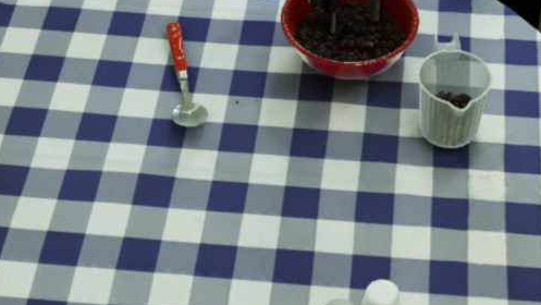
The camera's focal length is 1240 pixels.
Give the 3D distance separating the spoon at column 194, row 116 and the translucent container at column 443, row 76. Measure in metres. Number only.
0.29
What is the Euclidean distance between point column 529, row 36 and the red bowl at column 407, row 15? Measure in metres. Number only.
0.16
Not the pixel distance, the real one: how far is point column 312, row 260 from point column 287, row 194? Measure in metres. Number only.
0.09
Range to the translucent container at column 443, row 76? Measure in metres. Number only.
1.41
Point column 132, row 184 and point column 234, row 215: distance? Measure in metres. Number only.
0.12
